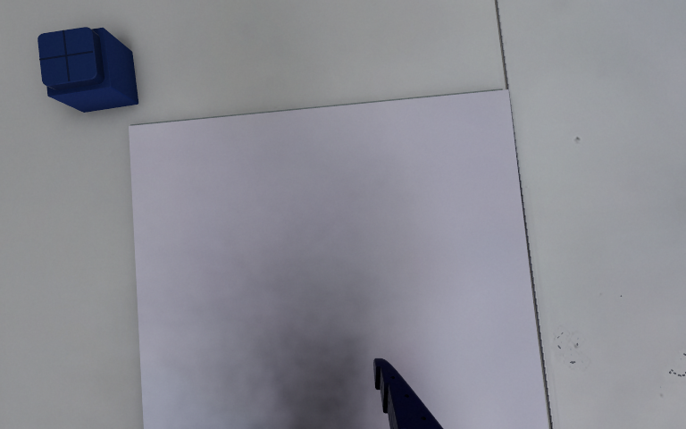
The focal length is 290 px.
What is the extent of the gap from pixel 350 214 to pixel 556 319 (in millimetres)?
125

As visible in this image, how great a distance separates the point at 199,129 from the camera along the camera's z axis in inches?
6.19

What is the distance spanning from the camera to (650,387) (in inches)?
6.03

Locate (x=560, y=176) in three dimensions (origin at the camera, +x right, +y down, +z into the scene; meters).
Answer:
(0.120, -0.021, 0.159)

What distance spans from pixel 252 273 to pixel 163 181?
0.227 feet

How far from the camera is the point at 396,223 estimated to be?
155 mm

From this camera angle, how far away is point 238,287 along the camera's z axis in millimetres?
153

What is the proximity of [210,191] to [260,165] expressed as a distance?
0.100ft

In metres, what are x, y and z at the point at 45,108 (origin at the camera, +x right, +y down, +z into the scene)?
(-0.167, -0.059, 0.161)

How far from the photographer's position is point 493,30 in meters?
0.163

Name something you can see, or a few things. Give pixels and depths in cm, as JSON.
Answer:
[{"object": "blue block", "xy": [95, 85], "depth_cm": 14.1}]

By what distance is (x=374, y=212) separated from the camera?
15.5cm

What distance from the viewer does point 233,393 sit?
0.150 metres

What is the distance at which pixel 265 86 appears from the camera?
0.161 m

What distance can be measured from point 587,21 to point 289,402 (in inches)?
10.50
